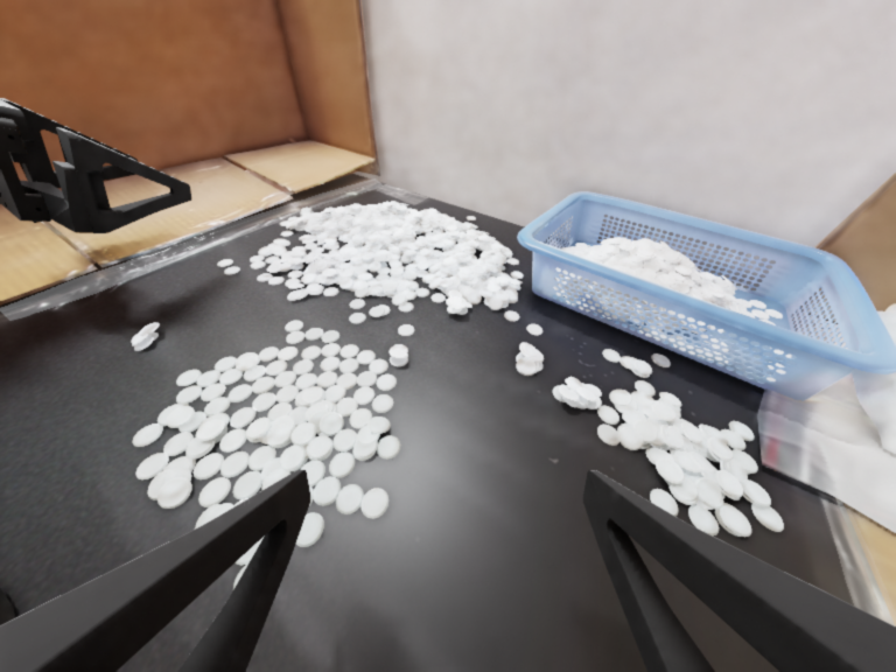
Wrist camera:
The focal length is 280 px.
Q1. hand lined up w/ the spot at (376, 253) to within 4.6 centimetres?
A1. no

Q2. How far is the blue mesh basket located at (784, 295) beyond where the jaws currently end, along the gripper axis in centimetres? A rough figure will do.
A2. approx. 23 centimetres

Q3. Approach-axis distance from fingertips to the spot at (837, 348), please. (in centimetres) A rough figure will do.
A3. approx. 9 centimetres

Q4. what in-plane offset gets the end effector aligned with the blue mesh basket located at (784, 295) in the wrist cam view
(in centimetres) A rough figure will do.
A4. right by 38 centimetres, then up by 3 centimetres

Q5. Before grasping the spot at (837, 348), does the gripper need to go left?
A5. no

Q6. Would you say the end effector should go up or down, in its camera view, to point directly at the spot at (837, 348)?
A6. up

Q7. What about the spot at (807, 431), within 20 centimetres of the jaw tips?
A7. no

Q8. Measured only along the gripper's pointing direction, how far away from the fingertips is the spot at (376, 253) in centimetres? A rough figure will do.
A8. approx. 28 centimetres

